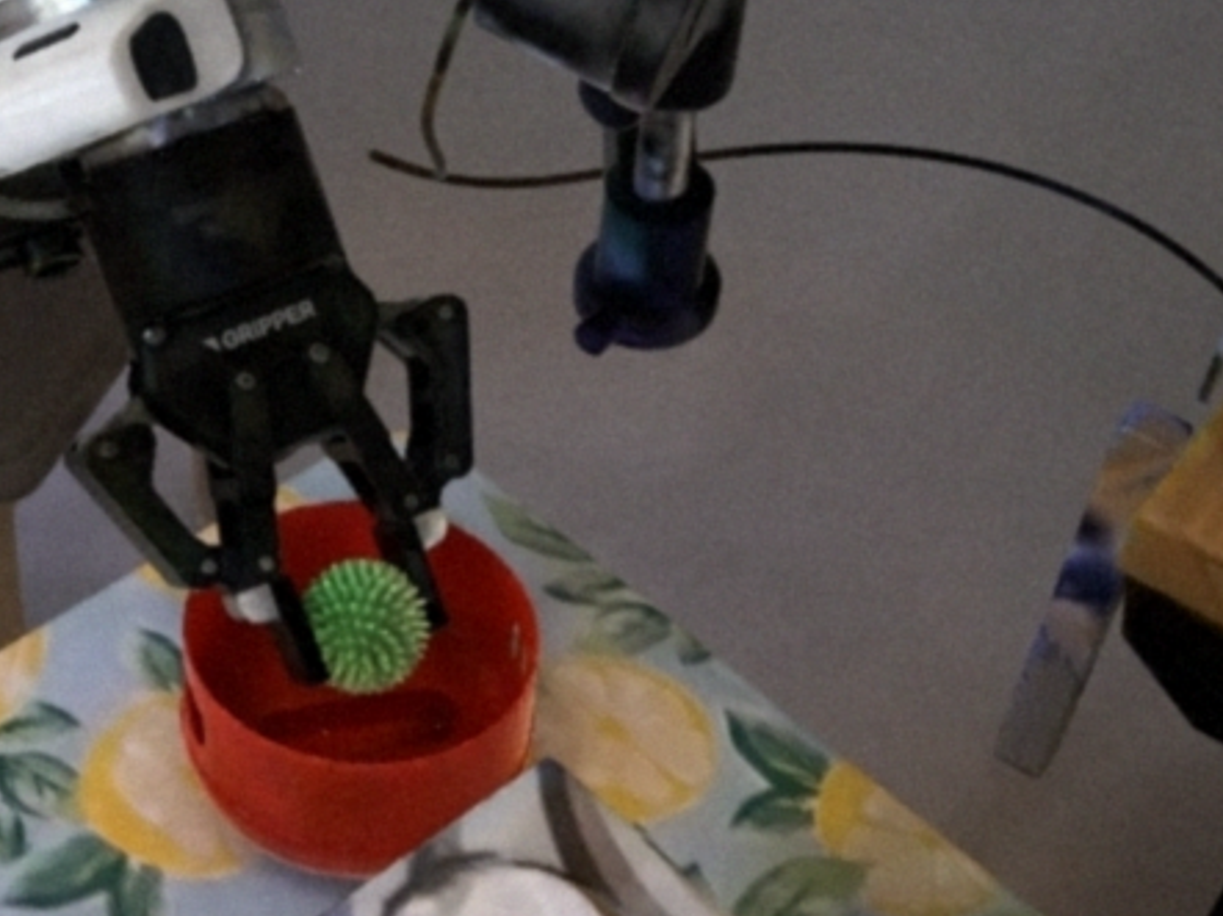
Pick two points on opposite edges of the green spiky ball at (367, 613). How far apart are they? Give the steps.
Actual size ~ 4.3 cm
Edge pixels: (351, 561), (390, 688)
Size in pixels = sqrt((390 - 351)**2 + (688 - 561)**2) = 133 px
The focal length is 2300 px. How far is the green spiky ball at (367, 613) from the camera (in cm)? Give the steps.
Depth = focal length * actual size / size in pixels = 2300 * 4.3 / 133 = 74.4 cm
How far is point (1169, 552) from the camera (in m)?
0.83
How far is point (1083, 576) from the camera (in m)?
0.91
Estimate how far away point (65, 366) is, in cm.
139.8
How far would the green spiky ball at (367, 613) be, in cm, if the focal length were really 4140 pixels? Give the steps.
Depth = focal length * actual size / size in pixels = 4140 * 4.3 / 133 = 133.8 cm
